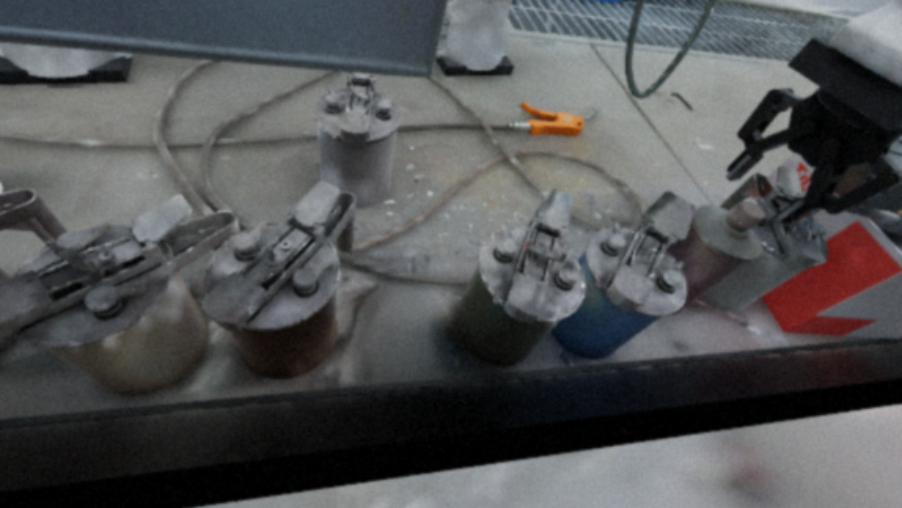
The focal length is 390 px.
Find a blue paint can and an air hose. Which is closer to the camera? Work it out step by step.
Blue paint can: pixel (634, 277), depth ≈ 40.5 cm
Air hose: pixel (245, 112), depth ≈ 67.7 cm
Depths: 40.5 < 67.7
Closer to the camera: blue paint can
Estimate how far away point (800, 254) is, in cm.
47.7
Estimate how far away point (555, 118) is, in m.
0.832
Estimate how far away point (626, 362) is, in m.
0.509
